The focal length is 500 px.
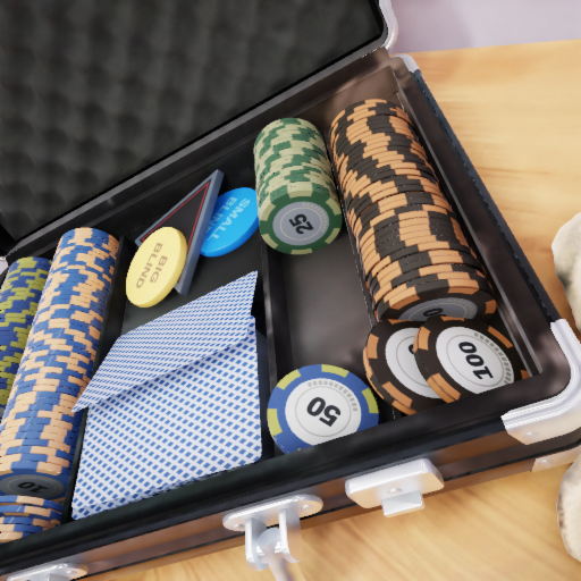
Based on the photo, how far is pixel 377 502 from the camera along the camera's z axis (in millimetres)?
149

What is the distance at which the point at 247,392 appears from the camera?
194 mm

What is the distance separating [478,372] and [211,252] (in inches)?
6.40

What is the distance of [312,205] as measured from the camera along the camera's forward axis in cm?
22.8

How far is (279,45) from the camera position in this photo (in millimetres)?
281

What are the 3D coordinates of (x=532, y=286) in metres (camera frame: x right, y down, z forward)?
(0.073, -0.001, 0.150)

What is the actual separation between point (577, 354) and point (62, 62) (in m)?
0.308

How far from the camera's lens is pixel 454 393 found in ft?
0.485

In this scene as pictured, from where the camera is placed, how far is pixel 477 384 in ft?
0.501

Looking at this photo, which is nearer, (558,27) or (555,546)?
(555,546)

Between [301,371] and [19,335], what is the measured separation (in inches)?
7.19

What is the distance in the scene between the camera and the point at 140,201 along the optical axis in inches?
11.96

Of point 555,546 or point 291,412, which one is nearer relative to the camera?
point 555,546

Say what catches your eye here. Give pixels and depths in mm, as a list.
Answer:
- yellow round button (153,268): 281 mm
- black triangle (183,217): 294 mm
- toppled poker chip (406,396): 149 mm

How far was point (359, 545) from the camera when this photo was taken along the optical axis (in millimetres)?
167

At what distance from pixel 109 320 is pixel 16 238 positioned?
0.459ft

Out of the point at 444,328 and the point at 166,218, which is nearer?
the point at 444,328

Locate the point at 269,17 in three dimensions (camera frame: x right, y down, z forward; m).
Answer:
(-0.012, -0.152, 0.278)
